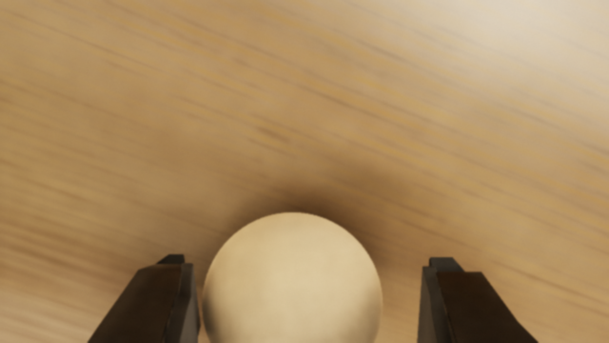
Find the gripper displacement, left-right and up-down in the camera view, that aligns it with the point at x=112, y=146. 1.8 inches left; 1.1 inches up
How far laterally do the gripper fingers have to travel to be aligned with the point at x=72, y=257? 2.4 inches left
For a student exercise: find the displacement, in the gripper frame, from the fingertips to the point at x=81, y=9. 1.9 inches left; 2.3 inches up; 0.9 inches forward
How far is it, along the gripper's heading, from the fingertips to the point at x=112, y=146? About 0.8 inches
